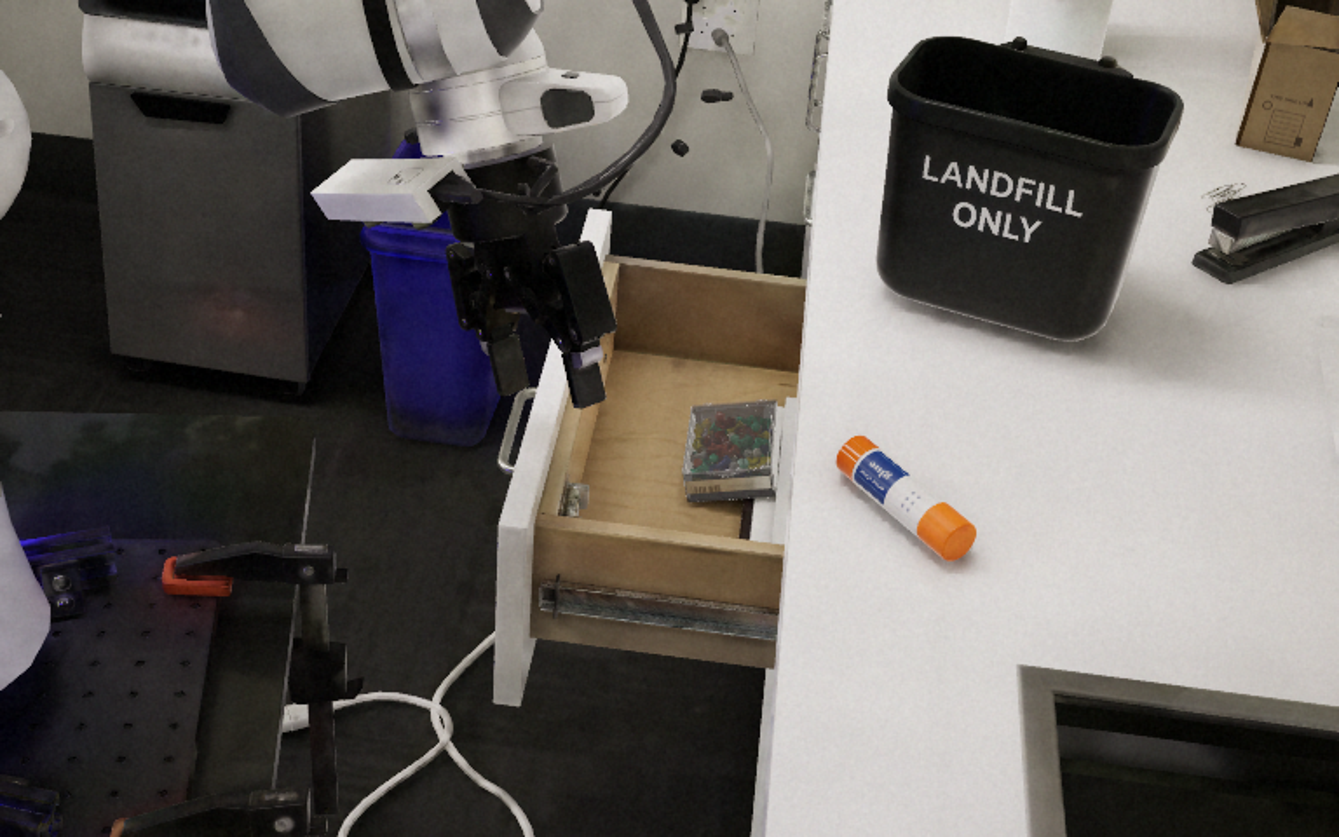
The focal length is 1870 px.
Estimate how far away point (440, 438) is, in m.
2.616
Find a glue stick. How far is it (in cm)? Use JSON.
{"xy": [897, 499], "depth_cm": 112.9}
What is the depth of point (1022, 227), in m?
1.274
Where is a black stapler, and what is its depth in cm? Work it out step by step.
Location: (1242, 232)
Endpoints: (1258, 193), (1277, 266)
Size in the image = sqrt((1277 - 1258)**2 + (266 - 193)**2) = 75 px
Physical size ~ 5.9 cm
Distance = focal length * physical size / size in the image = 1870 * 5.9 / 75 = 147.1 cm
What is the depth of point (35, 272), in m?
2.918
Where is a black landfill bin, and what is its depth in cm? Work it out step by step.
Location: (1006, 135)
Endpoints: (976, 318), (1048, 49)
Size in the image = sqrt((1048 - 976)**2 + (318 - 49)**2) = 278 px
Physical size ~ 20.1 cm
Distance = focal length * physical size / size in the image = 1870 * 20.1 / 278 = 135.2 cm
